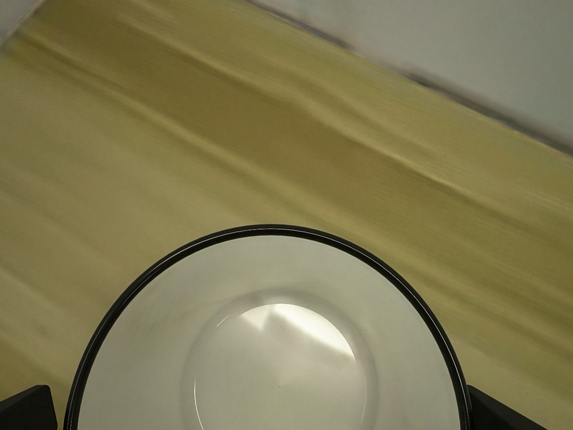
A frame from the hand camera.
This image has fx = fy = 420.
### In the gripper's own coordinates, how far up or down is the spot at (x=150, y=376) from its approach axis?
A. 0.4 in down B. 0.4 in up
A

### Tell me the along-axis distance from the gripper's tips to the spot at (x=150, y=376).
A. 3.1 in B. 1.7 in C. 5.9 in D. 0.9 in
D

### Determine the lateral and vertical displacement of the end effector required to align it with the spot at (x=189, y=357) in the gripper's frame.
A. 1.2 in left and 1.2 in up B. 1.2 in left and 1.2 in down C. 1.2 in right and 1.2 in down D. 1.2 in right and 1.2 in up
B

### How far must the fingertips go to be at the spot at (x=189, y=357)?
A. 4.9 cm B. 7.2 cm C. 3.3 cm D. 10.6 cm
B

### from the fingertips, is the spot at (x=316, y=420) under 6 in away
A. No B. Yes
B

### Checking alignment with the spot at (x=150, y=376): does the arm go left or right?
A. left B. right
A

